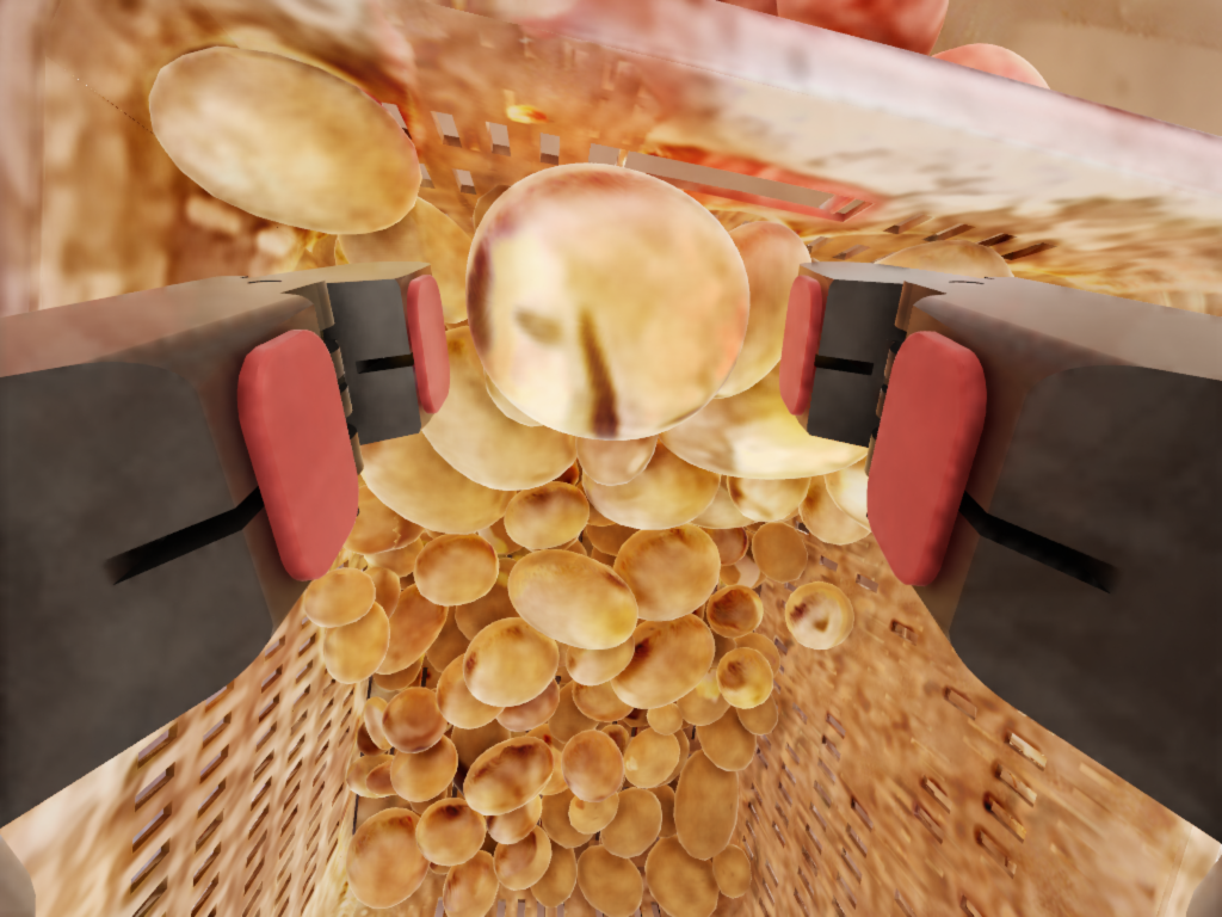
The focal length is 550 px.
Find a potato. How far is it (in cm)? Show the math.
Pixel: (606, 320)
Edges: (465, 274), (745, 330)
Apparent size = sqrt((745 - 465)**2 + (330 - 274)**2) = 286 px
Actual size ~ 8.0 cm
Depth = focal length * actual size / apparent size = 550 * 8.0 / 286 = 15.4 cm
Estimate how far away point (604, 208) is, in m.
0.136
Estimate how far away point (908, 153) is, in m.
0.150
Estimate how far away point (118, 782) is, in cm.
17.6
